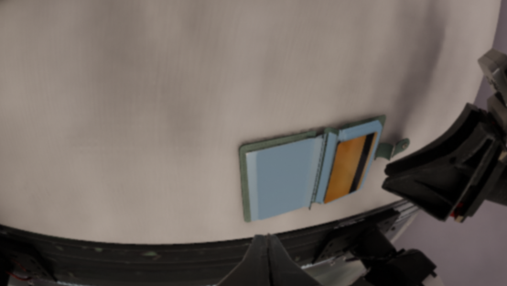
- The gold card seen at column 356, row 161, left or right of the fingertips, and how much?
A) 10.1 cm to the left
B) 10.1 cm to the right
- B
- Is point column 193, row 176 found on the right side of the jaws from the camera's view?
A) No
B) Yes
- A
- Is point column 51, row 104 leftward or rightward of the gripper?
A) right
B) left
- B
- does the gripper need to shift left to line up with the card holder seen at column 290, row 181
A) No
B) Yes
- A
- Distance the end effector must still advance to draw level with the card holder seen at column 290, row 181?
A) 4.2 cm
B) 2.0 cm
C) 8.8 cm
- C
- Question for the scene: gripper goes 20 cm ahead in its facing direction — is the gold card seen at column 356, row 161 still beyond it?
A) No
B) Yes
- A
- Robot, how far forward along the tool axis is point column 51, row 104 from your fingertips?
A) 3.7 cm
B) 2.0 cm
- A
